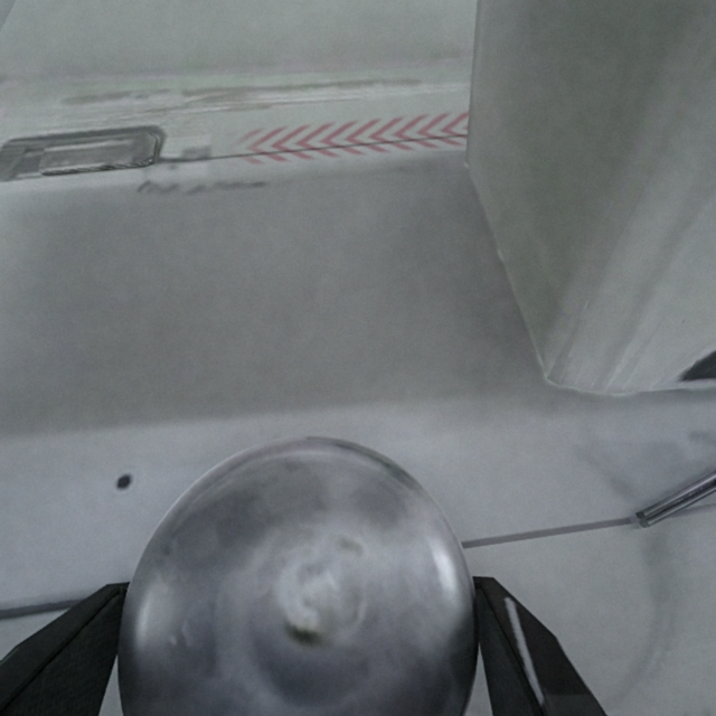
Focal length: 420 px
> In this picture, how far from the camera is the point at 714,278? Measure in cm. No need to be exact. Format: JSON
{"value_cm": 9}
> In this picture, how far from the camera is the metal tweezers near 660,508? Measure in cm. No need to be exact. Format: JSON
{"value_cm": 12}
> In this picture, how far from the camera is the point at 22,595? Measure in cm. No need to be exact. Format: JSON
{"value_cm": 12}
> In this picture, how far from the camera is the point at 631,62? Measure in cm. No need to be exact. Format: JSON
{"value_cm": 7}
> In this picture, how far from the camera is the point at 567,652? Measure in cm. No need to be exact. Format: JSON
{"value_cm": 11}
